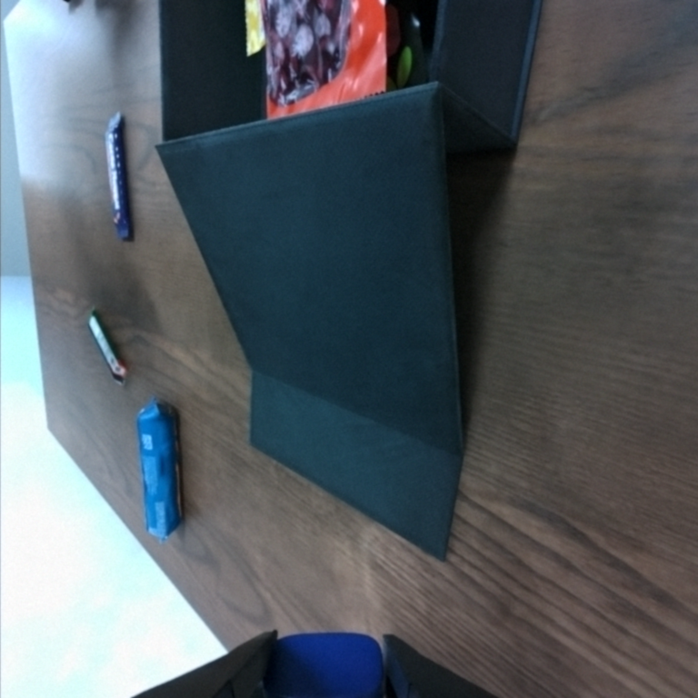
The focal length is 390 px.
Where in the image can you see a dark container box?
(296, 279)

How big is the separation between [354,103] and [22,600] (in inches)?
28.32

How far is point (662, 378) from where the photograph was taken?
0.16 meters

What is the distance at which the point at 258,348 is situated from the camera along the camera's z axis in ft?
1.03

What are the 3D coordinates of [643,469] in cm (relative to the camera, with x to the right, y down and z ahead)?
(12.9, 5.3, 17.1)

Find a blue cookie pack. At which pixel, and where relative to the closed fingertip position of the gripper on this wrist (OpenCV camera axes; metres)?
(161, 496), offset (-0.210, 0.052, 0.302)

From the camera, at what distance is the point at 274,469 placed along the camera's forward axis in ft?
1.14

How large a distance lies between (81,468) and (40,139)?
59.2 cm

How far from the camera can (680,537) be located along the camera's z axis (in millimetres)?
166

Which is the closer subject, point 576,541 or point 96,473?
point 576,541

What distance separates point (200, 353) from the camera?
1.328 feet

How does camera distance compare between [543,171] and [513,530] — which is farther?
[513,530]

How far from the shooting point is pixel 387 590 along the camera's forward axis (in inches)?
10.98

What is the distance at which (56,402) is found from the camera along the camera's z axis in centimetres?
81.0

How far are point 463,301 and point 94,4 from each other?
576mm

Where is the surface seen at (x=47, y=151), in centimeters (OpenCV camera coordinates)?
(-49.1, -32.2, 63.4)

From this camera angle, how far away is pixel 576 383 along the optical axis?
0.601ft

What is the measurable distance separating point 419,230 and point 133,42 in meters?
0.45

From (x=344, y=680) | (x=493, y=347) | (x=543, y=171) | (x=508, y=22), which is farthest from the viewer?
(x=493, y=347)
